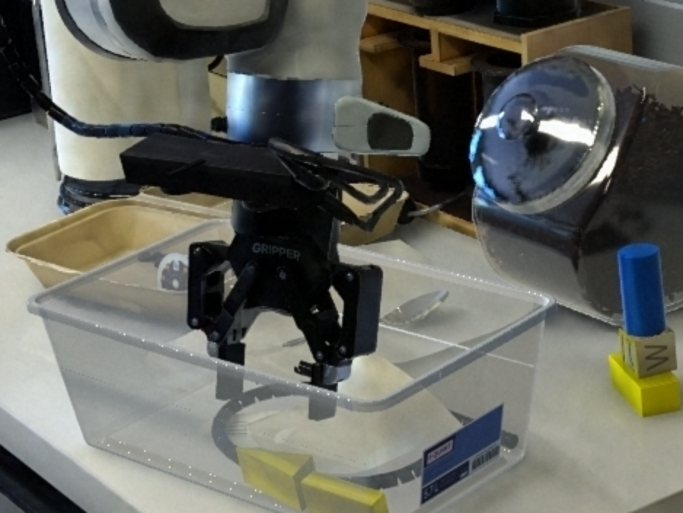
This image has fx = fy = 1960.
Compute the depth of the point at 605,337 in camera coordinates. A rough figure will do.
From where the picture was taken, the point at 605,337 is about 1.5 metres away.
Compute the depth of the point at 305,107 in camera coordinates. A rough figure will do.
From where the picture was taken, the point at 305,107 is about 1.2 metres away.
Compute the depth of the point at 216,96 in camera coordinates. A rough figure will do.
From where the picture was taken, the point at 216,96 is about 2.2 metres away.
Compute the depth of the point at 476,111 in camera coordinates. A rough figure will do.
From where the picture was taken, the point at 476,111 is about 1.9 metres away.
